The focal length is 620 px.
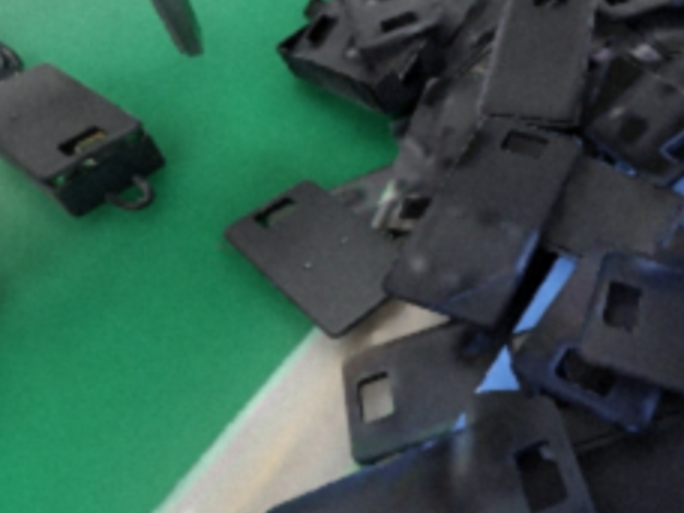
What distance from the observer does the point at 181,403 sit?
0.207 m

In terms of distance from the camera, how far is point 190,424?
0.202 meters

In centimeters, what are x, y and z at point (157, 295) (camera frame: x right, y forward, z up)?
(-5.0, 23.3, -1.1)

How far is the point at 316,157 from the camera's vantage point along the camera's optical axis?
0.256 m

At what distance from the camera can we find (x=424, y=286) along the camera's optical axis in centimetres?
16.9

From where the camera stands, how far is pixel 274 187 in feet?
0.825

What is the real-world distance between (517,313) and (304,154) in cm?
12.0

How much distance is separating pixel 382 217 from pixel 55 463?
0.106 meters

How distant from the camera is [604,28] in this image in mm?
229

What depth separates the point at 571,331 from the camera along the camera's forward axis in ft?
0.472

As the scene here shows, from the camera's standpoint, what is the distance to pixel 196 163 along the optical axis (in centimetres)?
26.8

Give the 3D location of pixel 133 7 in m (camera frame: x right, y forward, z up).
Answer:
(-0.088, 0.346, 0.121)
